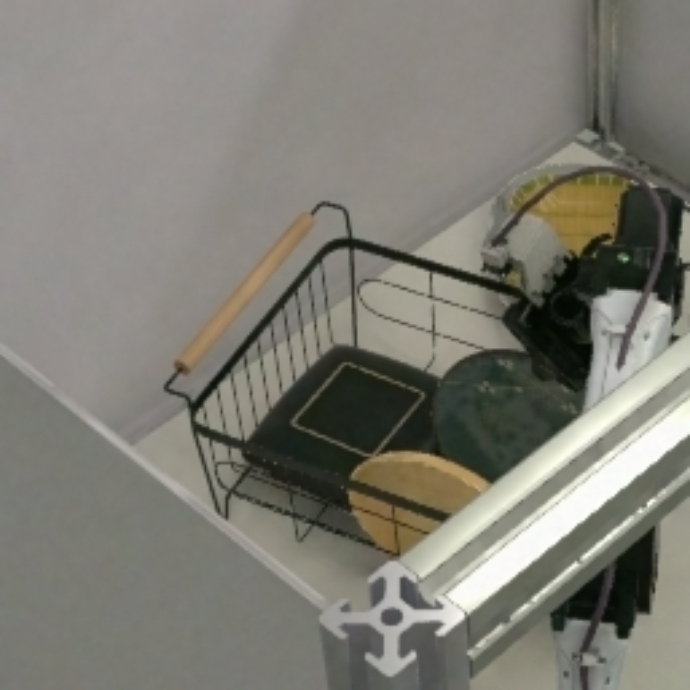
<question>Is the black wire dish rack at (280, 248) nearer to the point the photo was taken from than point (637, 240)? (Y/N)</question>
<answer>N.</answer>
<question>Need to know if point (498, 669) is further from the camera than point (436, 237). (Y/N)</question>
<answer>N.</answer>
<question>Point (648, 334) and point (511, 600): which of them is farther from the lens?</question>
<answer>point (648, 334)</answer>
